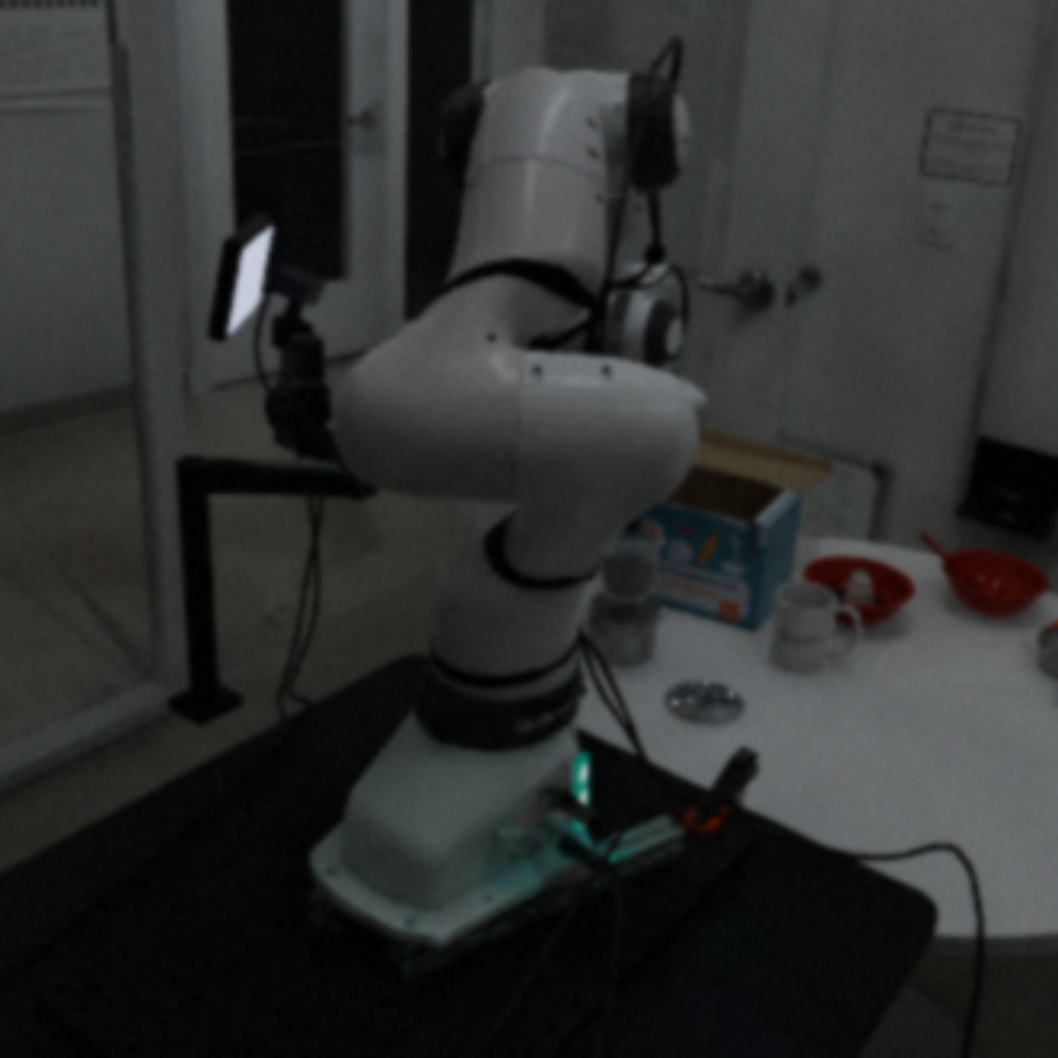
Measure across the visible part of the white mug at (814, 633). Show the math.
Physical size ≈ 12.0 cm
Edge pixels: (814, 583), (814, 672)
Apparent size = 672 - 583 = 89 px
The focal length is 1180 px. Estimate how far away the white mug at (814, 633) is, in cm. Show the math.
Distance from the camera = focal length * physical size / apparent size = 1180 * 12.0 / 89 = 159.1 cm
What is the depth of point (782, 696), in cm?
151.1
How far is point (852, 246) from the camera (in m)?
2.626
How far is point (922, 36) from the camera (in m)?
2.428
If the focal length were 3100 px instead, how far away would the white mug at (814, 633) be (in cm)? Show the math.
Distance from the camera = focal length * physical size / apparent size = 3100 * 12.0 / 89 = 418.0 cm
